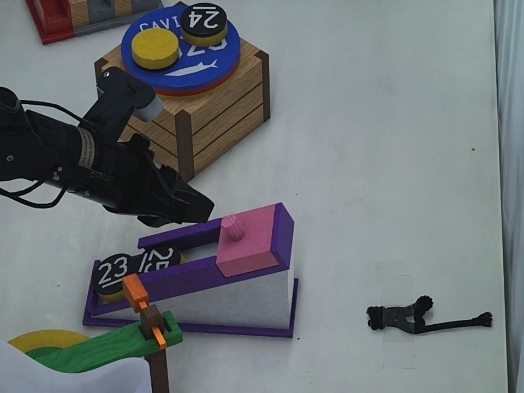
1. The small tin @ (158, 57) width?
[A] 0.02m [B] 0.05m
[B]
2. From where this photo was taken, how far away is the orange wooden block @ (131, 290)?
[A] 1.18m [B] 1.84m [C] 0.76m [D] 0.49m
[B]
